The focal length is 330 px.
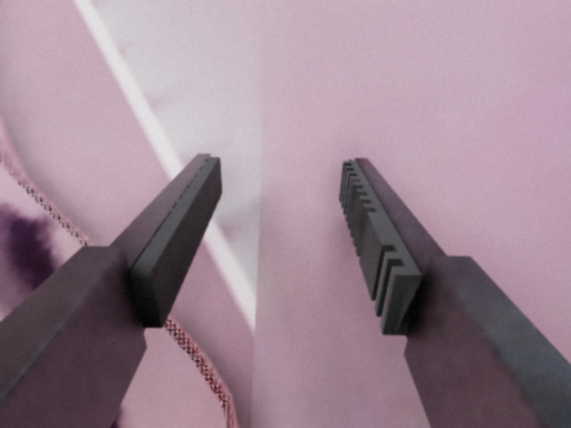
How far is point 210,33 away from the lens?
13.4 centimetres

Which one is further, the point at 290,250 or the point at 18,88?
the point at 18,88

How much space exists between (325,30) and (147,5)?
0.075 m

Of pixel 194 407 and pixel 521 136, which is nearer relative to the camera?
pixel 194 407

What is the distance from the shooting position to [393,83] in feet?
0.405

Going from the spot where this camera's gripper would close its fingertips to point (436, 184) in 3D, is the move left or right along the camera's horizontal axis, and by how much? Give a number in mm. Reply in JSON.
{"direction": "right", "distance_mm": 52}

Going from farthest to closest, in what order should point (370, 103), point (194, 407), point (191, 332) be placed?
point (370, 103), point (191, 332), point (194, 407)

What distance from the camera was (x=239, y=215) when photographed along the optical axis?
11.2 cm

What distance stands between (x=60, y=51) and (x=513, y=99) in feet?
0.569

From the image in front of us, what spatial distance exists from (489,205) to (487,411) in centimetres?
9.4

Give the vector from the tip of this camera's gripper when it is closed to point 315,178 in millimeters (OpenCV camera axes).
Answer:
(11, -1, 13)

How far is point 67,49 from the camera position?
131 millimetres

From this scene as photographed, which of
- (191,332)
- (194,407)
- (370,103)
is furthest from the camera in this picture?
(370,103)

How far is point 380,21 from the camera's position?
0.132 meters

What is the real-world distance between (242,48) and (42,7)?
8.5cm

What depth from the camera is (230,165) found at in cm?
11.7

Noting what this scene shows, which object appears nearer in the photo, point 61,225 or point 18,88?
point 61,225

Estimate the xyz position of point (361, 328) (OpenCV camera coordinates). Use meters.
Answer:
(0.022, 0.034, 0.098)

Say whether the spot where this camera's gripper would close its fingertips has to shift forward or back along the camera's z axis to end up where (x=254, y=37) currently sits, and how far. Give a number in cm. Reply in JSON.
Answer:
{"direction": "forward", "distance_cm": 3.6}

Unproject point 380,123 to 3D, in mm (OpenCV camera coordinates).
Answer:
(34, -32, 118)

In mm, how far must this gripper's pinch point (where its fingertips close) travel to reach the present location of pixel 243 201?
21

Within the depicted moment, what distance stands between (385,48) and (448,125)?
0.039 metres

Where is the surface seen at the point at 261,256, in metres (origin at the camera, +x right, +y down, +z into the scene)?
(-0.008, 0.014, 0.106)

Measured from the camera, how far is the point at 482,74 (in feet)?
0.411

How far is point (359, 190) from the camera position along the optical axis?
0.248ft

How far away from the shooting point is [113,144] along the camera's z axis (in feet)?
0.390

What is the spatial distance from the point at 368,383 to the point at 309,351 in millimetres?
18
